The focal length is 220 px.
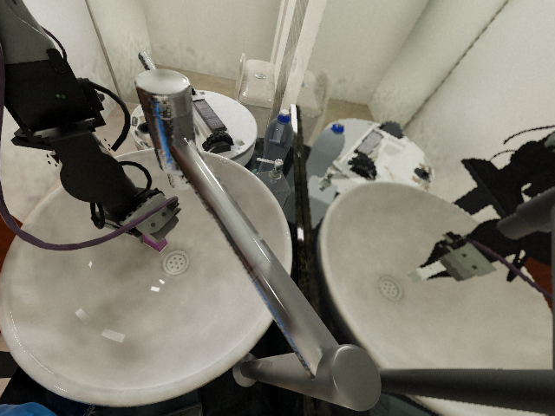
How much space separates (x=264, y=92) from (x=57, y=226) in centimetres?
92.5

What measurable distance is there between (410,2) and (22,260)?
55.4 cm

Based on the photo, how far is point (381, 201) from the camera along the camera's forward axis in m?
0.214

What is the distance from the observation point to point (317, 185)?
384 mm

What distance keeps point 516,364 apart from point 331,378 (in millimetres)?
83

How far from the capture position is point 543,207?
108mm

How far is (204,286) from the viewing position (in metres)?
0.418

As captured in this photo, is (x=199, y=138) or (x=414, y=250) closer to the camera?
(x=414, y=250)

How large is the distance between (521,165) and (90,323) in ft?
1.611

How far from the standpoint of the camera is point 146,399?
233 millimetres

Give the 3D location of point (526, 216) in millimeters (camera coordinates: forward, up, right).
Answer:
(113, -4, 110)

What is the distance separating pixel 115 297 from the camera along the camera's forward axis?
36.1 centimetres

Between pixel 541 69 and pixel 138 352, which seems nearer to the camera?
pixel 541 69

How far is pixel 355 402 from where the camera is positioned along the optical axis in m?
0.090

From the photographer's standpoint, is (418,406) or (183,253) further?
(183,253)

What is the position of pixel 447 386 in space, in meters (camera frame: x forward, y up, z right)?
(0.135, -0.099, 0.092)

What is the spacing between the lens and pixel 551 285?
102mm
